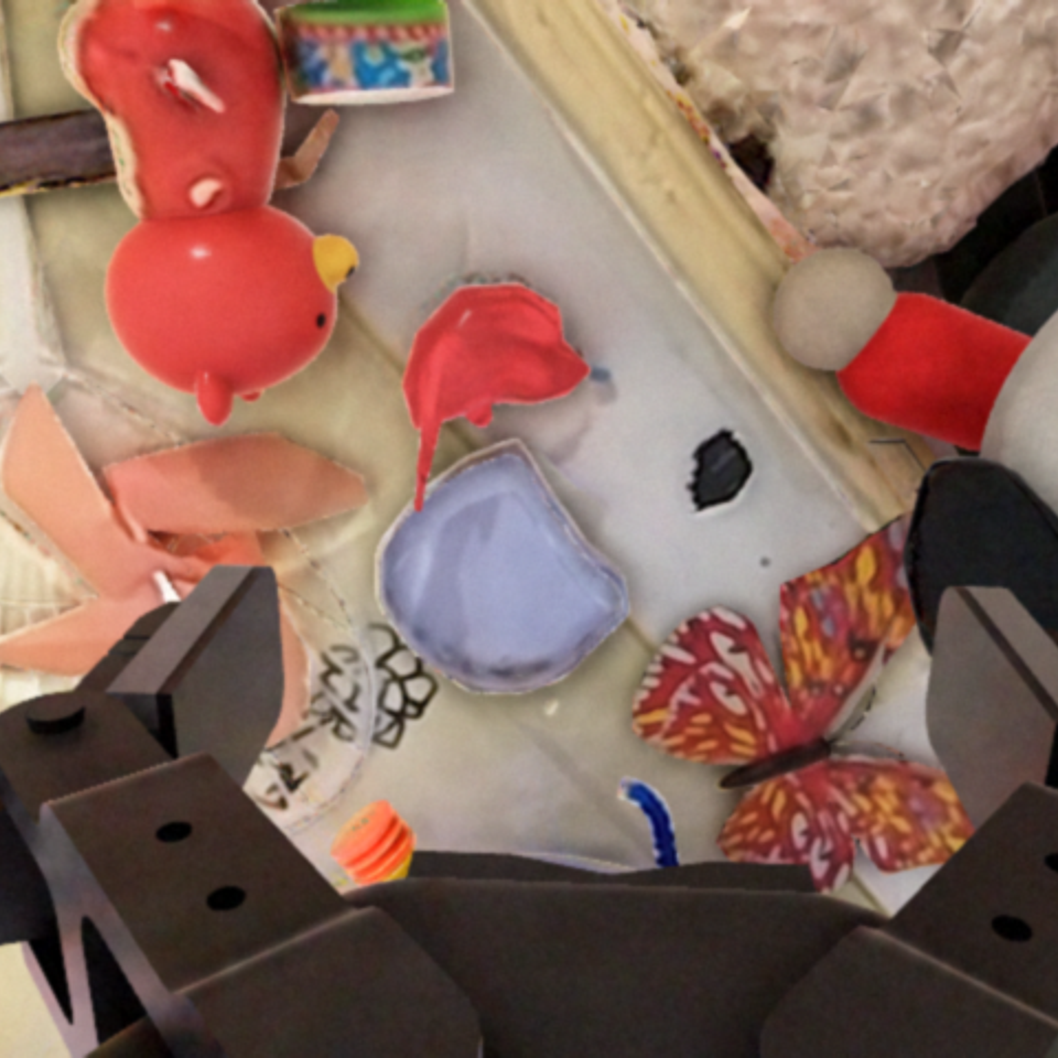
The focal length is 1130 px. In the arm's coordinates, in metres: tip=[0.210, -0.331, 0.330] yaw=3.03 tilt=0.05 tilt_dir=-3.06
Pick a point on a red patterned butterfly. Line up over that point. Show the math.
Red patterned butterfly: pixel (836, 644)
Where the gripper would land: (563, 324)
Gap right in the image ≈ 0.105 m
Gap up in the image ≈ -0.117 m
Image right, in the arm's axes = (cos(yaw), sin(yaw)) = (cos(3.03), sin(3.03)) = (-0.994, 0.111)
Image up, in the arm's axes = (-sin(yaw), cos(yaw)) = (-0.111, -0.994)
Move = gap right * image right + gap up * image up = 0.105 * (-0.994, 0.111) + (-0.117) * (-0.111, -0.994) = (-0.091, 0.128) m
Goal = tip + move = (0.210, -0.331) + (-0.091, 0.128) = (0.119, -0.203) m
Length of the move = sqrt((-0.091)^2 + 0.128^2) = 0.157 m
Lined up before moving (within 0.02 m)? 0.157 >= 0.02, so no
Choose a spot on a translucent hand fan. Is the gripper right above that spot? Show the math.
Translucent hand fan: pixel (1, 325)
Where the gripper would land: (563, 324)
Gap right in the image ≈ -0.189 m
Gap up in the image ≈ -0.003 m
Image right, in the arm's axes = (cos(yaw), sin(yaw)) = (cos(3.03), sin(3.03)) = (-0.994, 0.111)
Image up, in the arm's axes = (-sin(yaw), cos(yaw)) = (-0.111, -0.994)
Move = gap right * image right + gap up * image up = -0.189 * (-0.994, 0.111) + (-0.003) * (-0.111, -0.994) = (0.188, -0.018) m
Goal = tip + move = (0.210, -0.331) + (0.188, -0.018) = (0.398, -0.349) m
Length of the move = sqrt(0.188^2 + (-0.018)^2) = 0.189 m
Lined up (within 0.02 m)? 0.189 >= 0.02, so no
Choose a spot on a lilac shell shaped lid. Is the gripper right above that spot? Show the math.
Lilac shell shaped lid: pixel (530, 605)
Where the gripper would land: (563, 324)
Gap right in the image ≈ -0.011 m
Gap up in the image ≈ -0.104 m
Image right, in the arm's axes = (cos(yaw), sin(yaw)) = (cos(3.03), sin(3.03)) = (-0.994, 0.111)
Image up, in the arm's axes = (-sin(yaw), cos(yaw)) = (-0.111, -0.994)
Move = gap right * image right + gap up * image up = -0.011 * (-0.994, 0.111) + (-0.104) * (-0.111, -0.994) = (0.022, 0.102) m
Goal = tip + move = (0.210, -0.331) + (0.022, 0.102) = (0.232, -0.229) m
Length of the move = sqrt(0.022^2 + 0.102^2) = 0.104 m
Lined up (within 0.02 m)? 0.104 >= 0.02, so no
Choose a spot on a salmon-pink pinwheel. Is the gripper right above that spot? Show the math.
Salmon-pink pinwheel: pixel (38, 441)
Where the gripper would land: (563, 324)
Gap right in the image ≈ -0.176 m
Gap up in the image ≈ -0.040 m
Image right, in the arm's axes = (cos(yaw), sin(yaw)) = (cos(3.03), sin(3.03)) = (-0.994, 0.111)
Image up, in the arm's axes = (-sin(yaw), cos(yaw)) = (-0.111, -0.994)
Move = gap right * image right + gap up * image up = -0.176 * (-0.994, 0.111) + (-0.040) * (-0.111, -0.994) = (0.179, 0.020) m
Goal = tip + move = (0.210, -0.331) + (0.179, 0.020) = (0.389, -0.311) m
Length of the move = sqrt(0.179^2 + 0.020^2) = 0.180 m
Lined up (within 0.02 m)? 0.180 >= 0.02, so no
